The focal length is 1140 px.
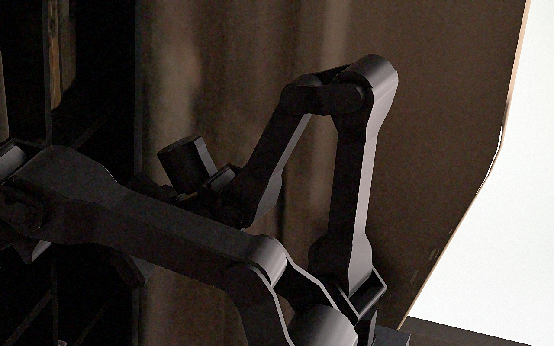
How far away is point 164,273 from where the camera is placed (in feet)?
5.842

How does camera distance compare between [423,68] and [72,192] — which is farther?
[423,68]

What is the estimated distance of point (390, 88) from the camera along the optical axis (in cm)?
130.3

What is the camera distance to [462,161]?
5.259 feet

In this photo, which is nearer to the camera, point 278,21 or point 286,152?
point 286,152

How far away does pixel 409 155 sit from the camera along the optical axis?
5.337 feet

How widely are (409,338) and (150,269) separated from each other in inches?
14.07

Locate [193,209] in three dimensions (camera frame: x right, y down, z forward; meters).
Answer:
(-0.109, 0.048, 1.490)

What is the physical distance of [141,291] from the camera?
71.53 inches

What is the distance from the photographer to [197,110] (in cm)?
165.2

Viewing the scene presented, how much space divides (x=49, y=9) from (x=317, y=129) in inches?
15.59

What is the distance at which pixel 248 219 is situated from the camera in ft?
4.725

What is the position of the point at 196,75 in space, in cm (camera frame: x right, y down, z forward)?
(-11.4, -13.9, 161.9)

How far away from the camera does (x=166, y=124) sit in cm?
165.0

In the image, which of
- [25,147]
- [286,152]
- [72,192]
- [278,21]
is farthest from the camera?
[278,21]

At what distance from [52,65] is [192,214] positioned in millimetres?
728

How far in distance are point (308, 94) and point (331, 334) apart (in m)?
0.475

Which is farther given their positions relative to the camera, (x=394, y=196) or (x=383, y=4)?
(x=394, y=196)

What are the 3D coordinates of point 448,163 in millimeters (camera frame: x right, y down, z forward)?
(243, -13, 1612)

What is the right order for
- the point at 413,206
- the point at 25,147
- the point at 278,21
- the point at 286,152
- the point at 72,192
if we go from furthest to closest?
the point at 413,206 → the point at 278,21 → the point at 286,152 → the point at 25,147 → the point at 72,192

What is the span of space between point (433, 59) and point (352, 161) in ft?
0.932

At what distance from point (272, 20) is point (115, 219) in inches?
26.48

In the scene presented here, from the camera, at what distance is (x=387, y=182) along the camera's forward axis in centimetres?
165.9
